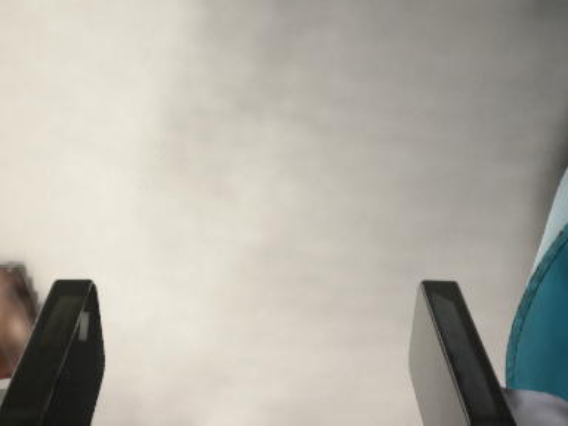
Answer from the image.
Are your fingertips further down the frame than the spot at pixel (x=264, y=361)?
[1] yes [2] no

[2] no

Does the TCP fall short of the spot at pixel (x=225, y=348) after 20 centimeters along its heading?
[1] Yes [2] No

[2] No

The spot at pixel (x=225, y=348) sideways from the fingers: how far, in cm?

1.2 centimeters left

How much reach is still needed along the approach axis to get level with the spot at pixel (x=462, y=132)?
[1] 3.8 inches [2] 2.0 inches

[1] 3.8 inches

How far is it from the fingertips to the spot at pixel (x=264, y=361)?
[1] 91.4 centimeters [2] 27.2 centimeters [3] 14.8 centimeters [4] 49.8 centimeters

[3] 14.8 centimeters

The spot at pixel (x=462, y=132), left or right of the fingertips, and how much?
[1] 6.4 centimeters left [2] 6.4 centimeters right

[2] 6.4 centimeters right

